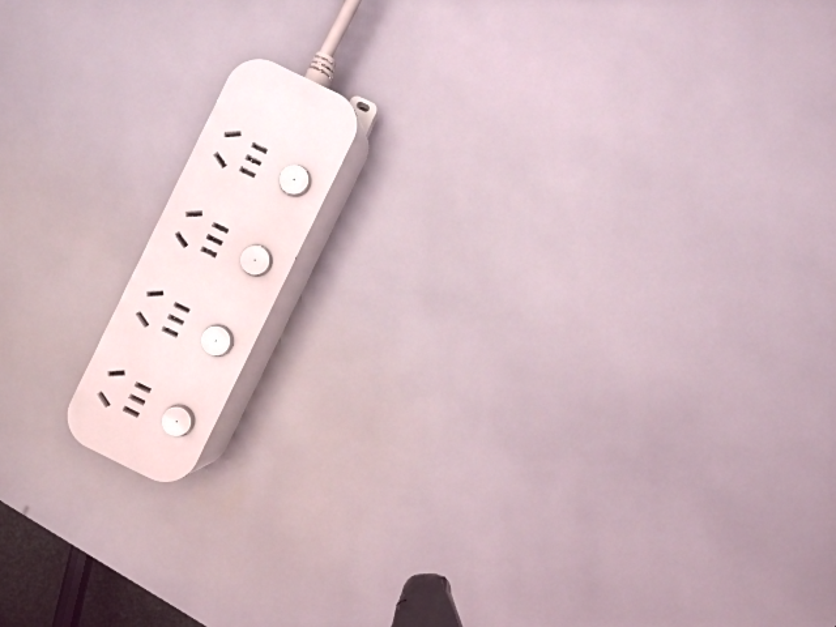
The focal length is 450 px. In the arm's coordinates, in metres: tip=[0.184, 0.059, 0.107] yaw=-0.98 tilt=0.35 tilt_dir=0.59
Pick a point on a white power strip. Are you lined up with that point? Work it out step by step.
White power strip: pixel (173, 393)
Going straight down, the gripper lands at: (424, 420)
Error right in the picture ≈ -0.118 m
Error up in the picture ≈ 0.026 m
Picture right, in the arm's axes = (cos(yaw), sin(yaw)) = (cos(-0.98), sin(-0.98)) = (0.557, -0.830)
Picture up, in the arm's axes = (-sin(yaw), cos(yaw)) = (0.830, 0.557)
Move = error right × picture right + error up × picture up = -0.118 × (0.557, -0.830) + 0.026 × (0.830, 0.557) = (-0.044, 0.112) m
Target = tip + move = (0.184, 0.059) + (-0.044, 0.112) = (0.140, 0.171) m
Length of the move = √((-0.044)² + 0.112²) = 0.120 m
Lined up (within 0.02 m)? 0.120 ≥ 0.02, so no
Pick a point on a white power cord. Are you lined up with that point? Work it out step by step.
White power cord: pixel (333, 37)
Going straight down, the gripper lands at: (424, 420)
Error right in the picture ≈ -0.034 m
Error up in the picture ≈ 0.196 m
Picture right, in the arm's axes = (cos(yaw), sin(yaw)) = (cos(-0.98), sin(-0.98)) = (0.557, -0.830)
Picture up, in the arm's axes = (-sin(yaw), cos(yaw)) = (0.830, 0.557)
Move = error right × picture right + error up × picture up = -0.034 × (0.557, -0.830) + 0.196 × (0.830, 0.557) = (0.144, 0.137) m
Target = tip + move = (0.184, 0.059) + (0.144, 0.137) = (0.328, 0.196) m
Length of the move = √(0.144² + 0.137²) = 0.199 m
Lined up (within 0.02 m)? 0.199 ≥ 0.02, so no
